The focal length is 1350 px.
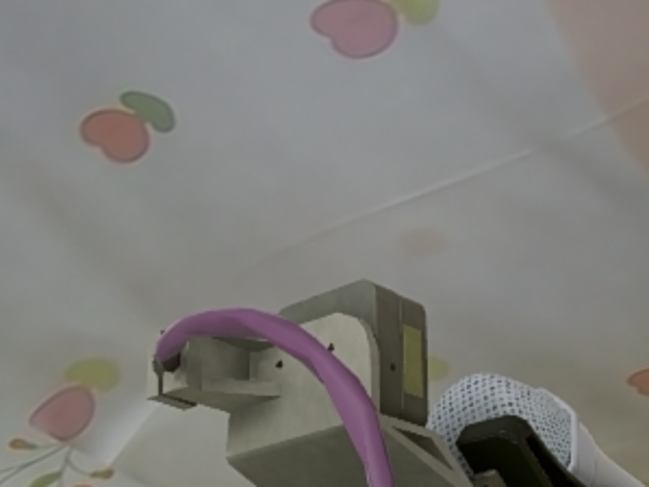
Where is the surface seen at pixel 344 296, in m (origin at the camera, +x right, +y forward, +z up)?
(0.006, 0.384, -0.015)

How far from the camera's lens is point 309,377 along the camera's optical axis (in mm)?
374

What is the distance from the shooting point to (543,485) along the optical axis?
0.388 m

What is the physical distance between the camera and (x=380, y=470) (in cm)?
27.7

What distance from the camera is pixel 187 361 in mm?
374

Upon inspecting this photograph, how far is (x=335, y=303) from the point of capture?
38.5 cm

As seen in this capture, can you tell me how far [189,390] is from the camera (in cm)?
37.4

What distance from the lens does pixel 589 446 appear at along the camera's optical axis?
45.0 centimetres

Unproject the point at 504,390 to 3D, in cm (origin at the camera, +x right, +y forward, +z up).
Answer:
(5.8, 43.5, -4.8)

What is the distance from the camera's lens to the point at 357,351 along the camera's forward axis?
36.4 centimetres

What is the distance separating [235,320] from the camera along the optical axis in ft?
1.056
